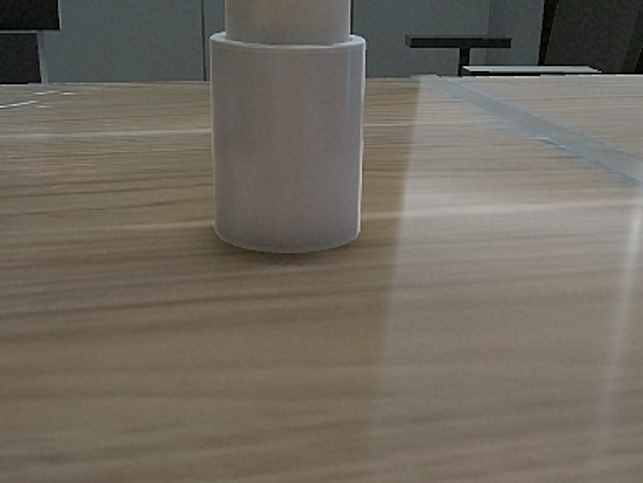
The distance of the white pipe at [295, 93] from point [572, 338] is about 7 centimeters.
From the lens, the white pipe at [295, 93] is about 19 centimeters away.
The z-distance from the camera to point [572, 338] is 16 centimeters.
